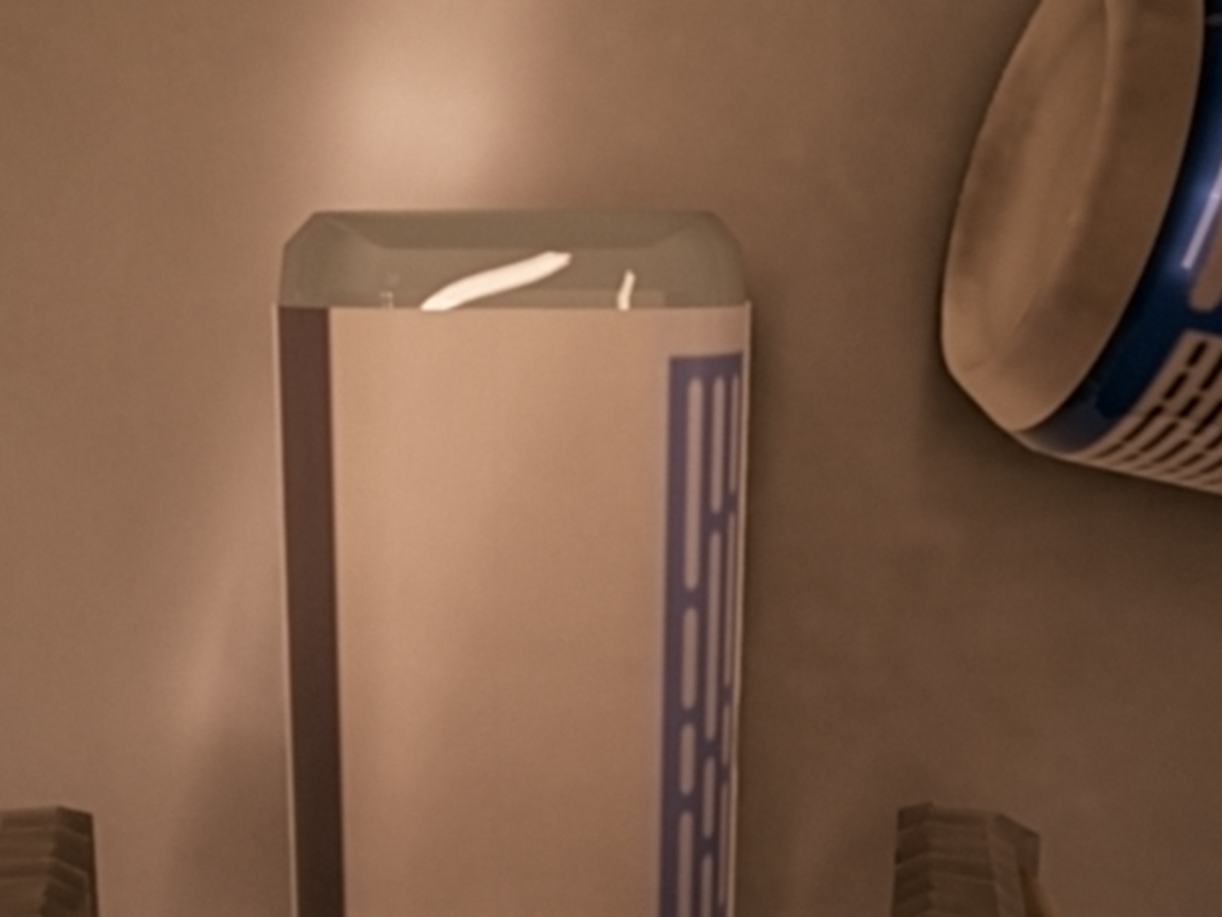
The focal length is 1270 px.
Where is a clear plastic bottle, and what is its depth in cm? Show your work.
Pixel: (543, 371)
Edges: (281, 562), (742, 562)
Apparent size = 742 - 281 = 461 px
Actual size ~ 5.5 cm
Depth = focal length * actual size / apparent size = 1270 * 5.5 / 461 = 15.2 cm
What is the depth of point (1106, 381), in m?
0.140
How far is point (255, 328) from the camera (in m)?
0.204
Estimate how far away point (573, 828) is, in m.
0.151
